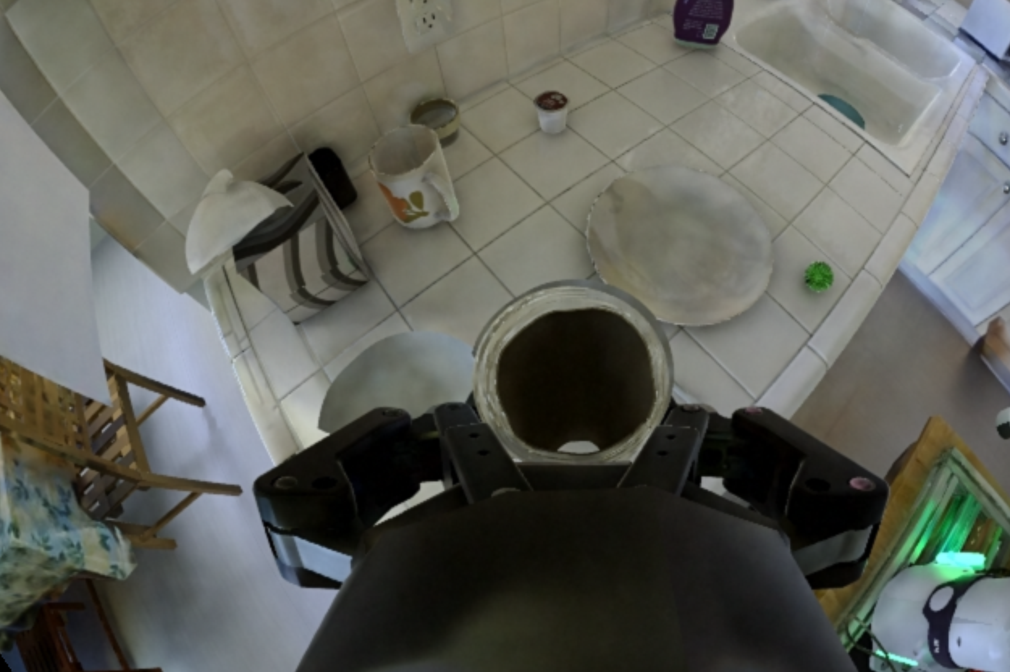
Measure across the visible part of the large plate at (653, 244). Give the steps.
True size: about 21.6 cm
Edges: (604, 190), (759, 296)
Apparent size = sqrt((759 - 604)^2 + (296 - 190)^2) = 188 px
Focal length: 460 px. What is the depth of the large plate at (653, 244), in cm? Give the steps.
Depth = focal length * true size / apparent size = 460 * 21.6 / 188 = 52.9 cm
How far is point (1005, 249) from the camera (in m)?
1.104
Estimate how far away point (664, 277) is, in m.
0.507
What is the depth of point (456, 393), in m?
0.204
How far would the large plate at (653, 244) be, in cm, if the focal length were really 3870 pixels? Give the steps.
Depth = focal length * true size / apparent size = 3870 * 21.6 / 188 = 444.6 cm
